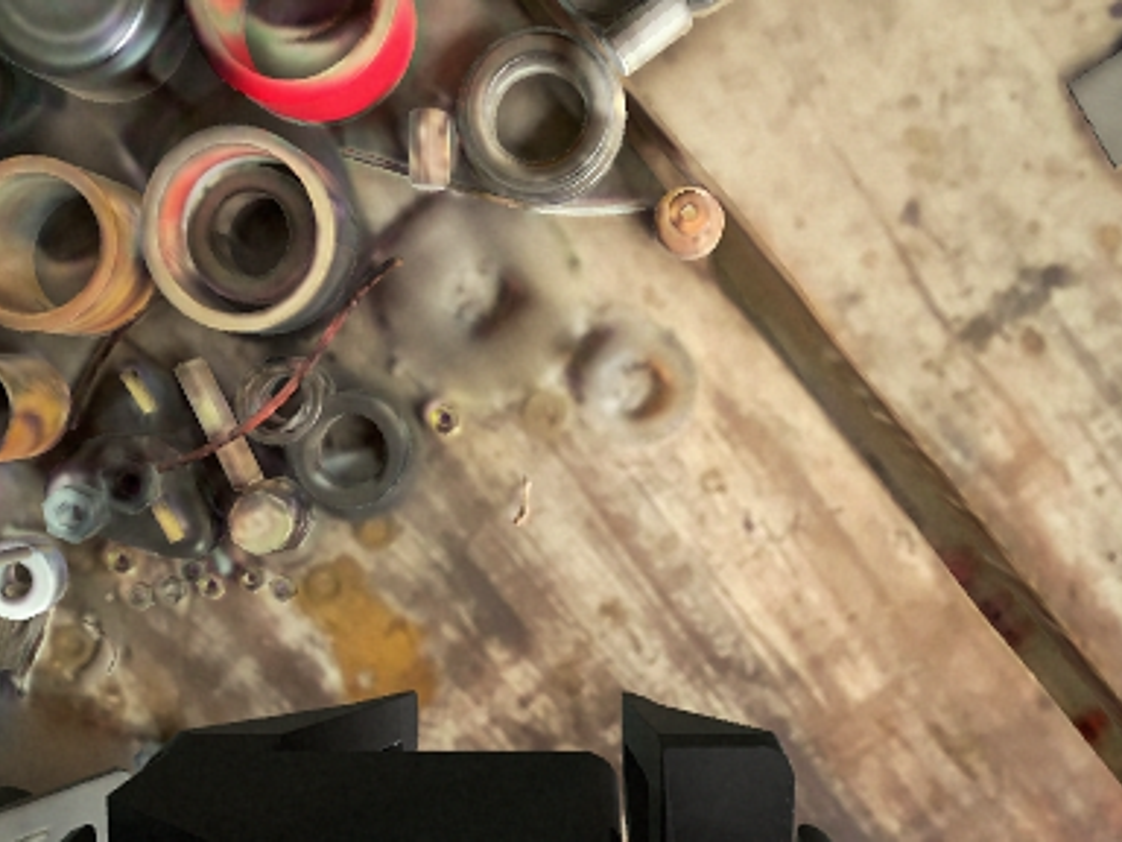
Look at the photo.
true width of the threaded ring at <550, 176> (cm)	4.2
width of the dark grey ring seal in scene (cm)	2.7
